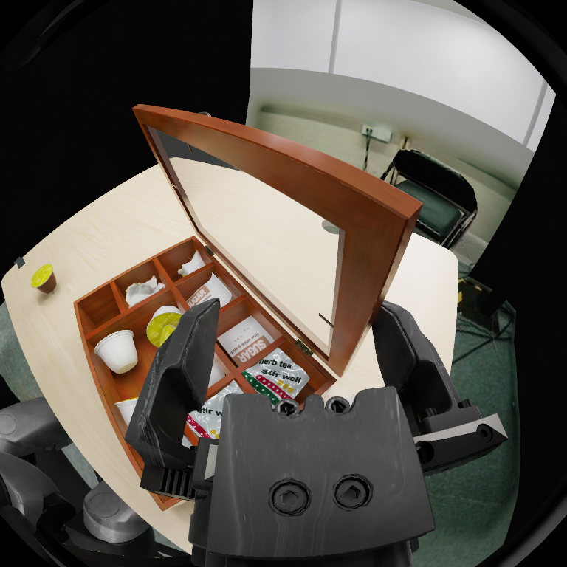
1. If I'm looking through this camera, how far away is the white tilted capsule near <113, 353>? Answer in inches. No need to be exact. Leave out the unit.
9
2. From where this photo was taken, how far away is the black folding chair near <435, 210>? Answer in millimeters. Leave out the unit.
1103
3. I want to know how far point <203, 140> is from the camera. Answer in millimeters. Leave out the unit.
104
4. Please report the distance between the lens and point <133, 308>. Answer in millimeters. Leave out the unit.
247
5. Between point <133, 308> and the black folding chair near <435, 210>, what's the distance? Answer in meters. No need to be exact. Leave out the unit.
1.35
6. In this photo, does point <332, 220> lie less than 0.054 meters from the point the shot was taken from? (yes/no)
No
